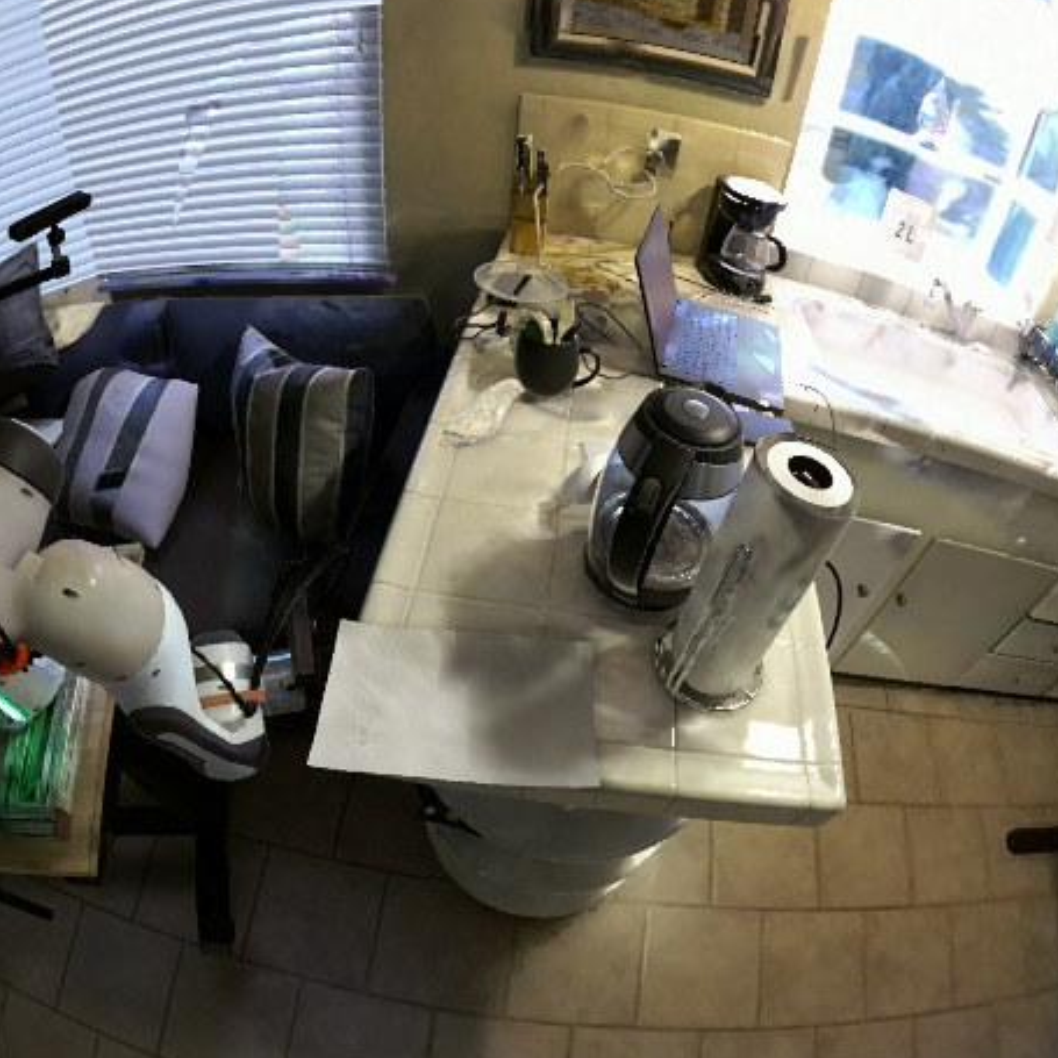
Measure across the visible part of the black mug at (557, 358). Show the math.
Actual size ≈ 13.1 cm
Opposite edges: (513, 358), (599, 358)
Size in pixels = 599 - 513 = 86 px
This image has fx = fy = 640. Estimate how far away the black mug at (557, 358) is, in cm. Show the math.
Distance from the camera = focal length × actual size / size in pixels = 640 × 13.1 / 86 = 97.5 cm
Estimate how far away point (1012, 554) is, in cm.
126.7
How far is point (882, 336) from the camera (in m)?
1.361
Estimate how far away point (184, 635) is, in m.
0.547
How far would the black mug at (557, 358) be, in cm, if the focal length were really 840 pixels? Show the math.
Distance from the camera = focal length × actual size / size in pixels = 840 × 13.1 / 86 = 128.0 cm
